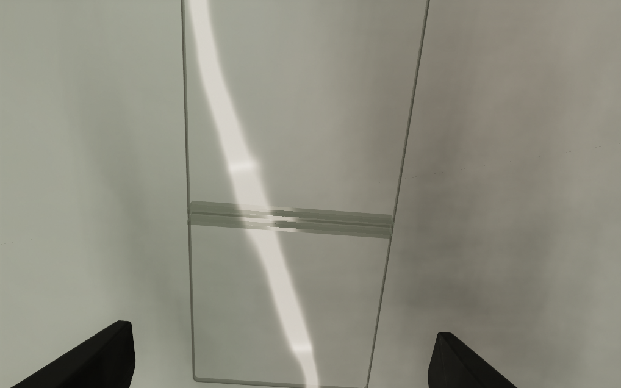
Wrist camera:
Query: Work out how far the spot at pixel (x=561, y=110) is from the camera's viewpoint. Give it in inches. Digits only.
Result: 4.3
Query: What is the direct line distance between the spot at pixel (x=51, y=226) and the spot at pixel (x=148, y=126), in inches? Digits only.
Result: 1.6
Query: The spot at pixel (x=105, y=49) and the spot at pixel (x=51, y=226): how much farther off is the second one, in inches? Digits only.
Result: 0.8
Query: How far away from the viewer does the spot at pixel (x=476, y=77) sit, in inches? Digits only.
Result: 4.2
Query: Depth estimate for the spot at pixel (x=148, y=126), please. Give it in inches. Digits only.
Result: 4.5
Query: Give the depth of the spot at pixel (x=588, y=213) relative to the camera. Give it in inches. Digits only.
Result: 4.8
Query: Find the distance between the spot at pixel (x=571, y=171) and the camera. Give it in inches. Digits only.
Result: 4.6
